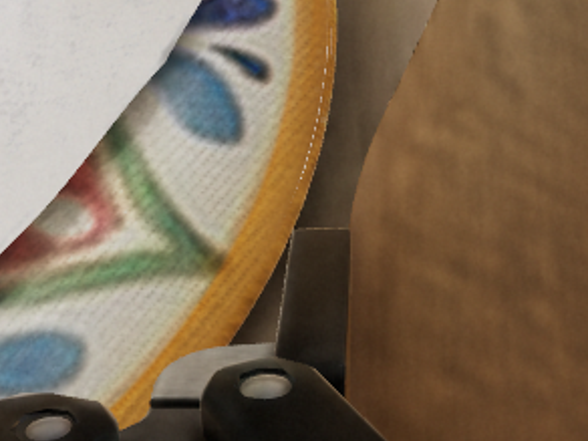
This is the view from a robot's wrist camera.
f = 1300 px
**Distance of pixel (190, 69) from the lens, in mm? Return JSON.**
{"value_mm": 271}

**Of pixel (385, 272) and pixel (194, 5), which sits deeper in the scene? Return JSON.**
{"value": "pixel (194, 5)"}

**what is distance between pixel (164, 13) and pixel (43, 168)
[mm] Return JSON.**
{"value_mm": 41}

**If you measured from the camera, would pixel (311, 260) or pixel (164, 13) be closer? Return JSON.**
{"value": "pixel (311, 260)"}

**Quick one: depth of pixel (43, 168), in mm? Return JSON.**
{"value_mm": 255}

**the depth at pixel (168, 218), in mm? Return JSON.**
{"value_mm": 255}

